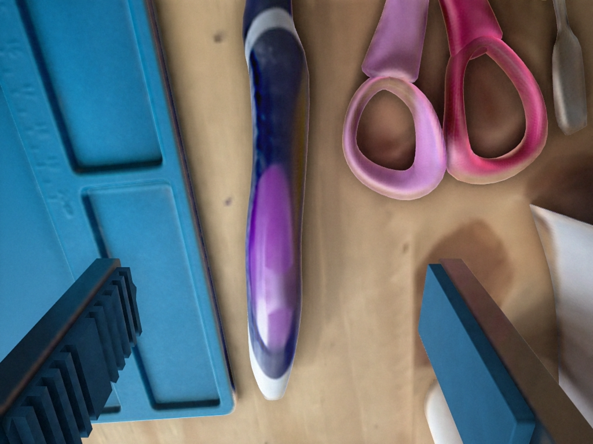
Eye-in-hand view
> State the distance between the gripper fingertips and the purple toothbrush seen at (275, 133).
approx. 0.042 metres
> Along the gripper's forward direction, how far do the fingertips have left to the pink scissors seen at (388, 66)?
approx. 0.020 metres
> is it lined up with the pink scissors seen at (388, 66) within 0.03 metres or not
nope
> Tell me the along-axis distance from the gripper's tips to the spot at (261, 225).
approx. 0.015 metres
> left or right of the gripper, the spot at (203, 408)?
left
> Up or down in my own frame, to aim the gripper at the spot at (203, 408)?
down
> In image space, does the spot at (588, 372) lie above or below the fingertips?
below
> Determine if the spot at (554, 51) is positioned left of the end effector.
nope
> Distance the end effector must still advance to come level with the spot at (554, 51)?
approx. 0.022 metres
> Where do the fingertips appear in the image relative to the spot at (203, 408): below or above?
above
